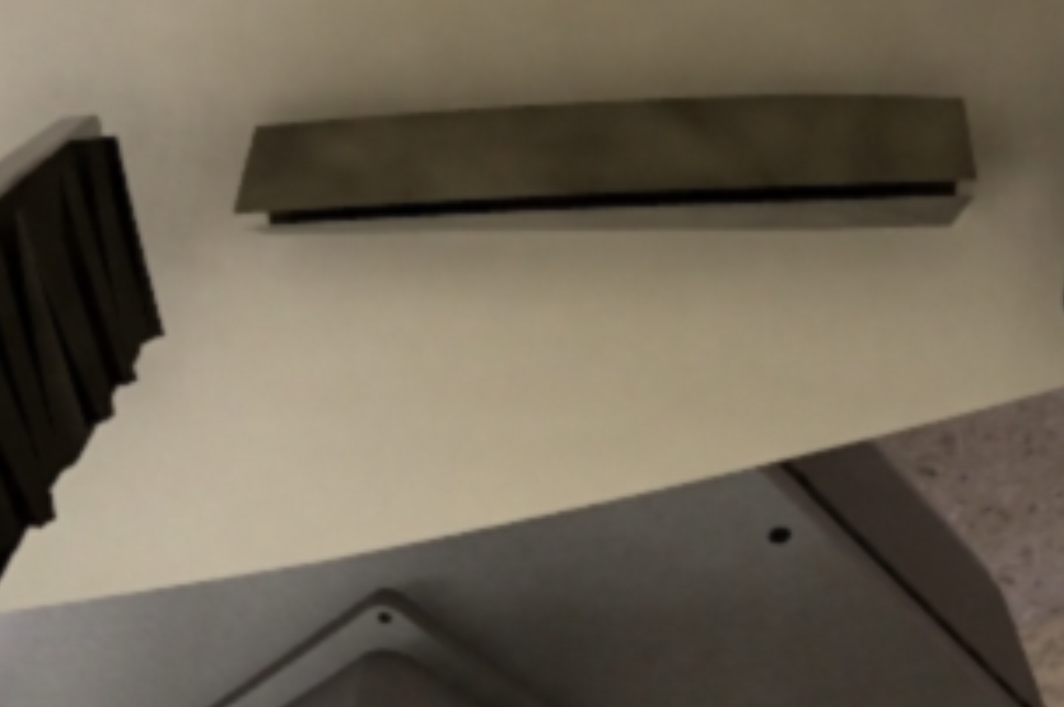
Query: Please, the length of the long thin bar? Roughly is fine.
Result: 6 cm.
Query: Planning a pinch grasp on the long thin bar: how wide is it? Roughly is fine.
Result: 1 cm.
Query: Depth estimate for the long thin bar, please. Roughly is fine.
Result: 9 cm.
